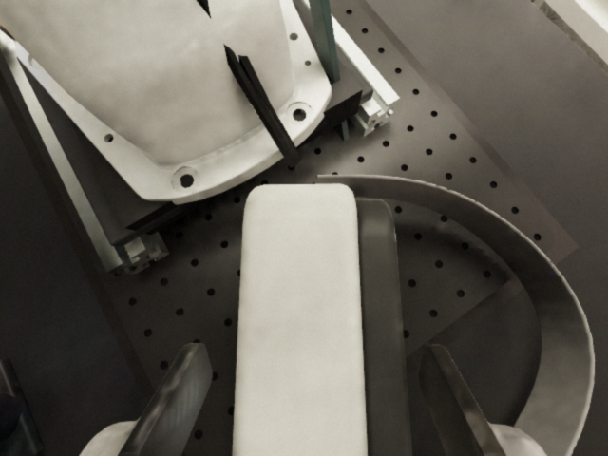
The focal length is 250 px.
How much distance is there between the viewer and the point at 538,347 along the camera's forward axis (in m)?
0.178

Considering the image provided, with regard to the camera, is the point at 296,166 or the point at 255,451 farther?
the point at 296,166

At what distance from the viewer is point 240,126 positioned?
147 mm

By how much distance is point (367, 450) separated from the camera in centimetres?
10.0

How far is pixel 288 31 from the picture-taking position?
6.66 inches

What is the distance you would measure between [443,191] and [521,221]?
0.319ft

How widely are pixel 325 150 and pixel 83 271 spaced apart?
21.6 centimetres

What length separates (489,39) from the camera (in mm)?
232

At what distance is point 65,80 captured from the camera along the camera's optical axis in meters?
0.108

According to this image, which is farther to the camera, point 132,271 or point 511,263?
point 132,271

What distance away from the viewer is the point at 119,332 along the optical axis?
0.200 metres

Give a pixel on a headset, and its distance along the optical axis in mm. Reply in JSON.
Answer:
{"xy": [294, 247], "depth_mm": 114}

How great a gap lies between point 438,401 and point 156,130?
0.543ft

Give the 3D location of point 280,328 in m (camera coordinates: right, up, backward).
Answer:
(-0.009, -0.042, -0.108)

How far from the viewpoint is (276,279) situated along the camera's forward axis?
0.112 metres

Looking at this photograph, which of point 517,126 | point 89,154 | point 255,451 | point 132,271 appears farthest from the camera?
point 517,126

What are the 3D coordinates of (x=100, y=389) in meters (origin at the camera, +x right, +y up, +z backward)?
(-0.147, -0.118, -0.194)

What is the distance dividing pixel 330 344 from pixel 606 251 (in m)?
0.250
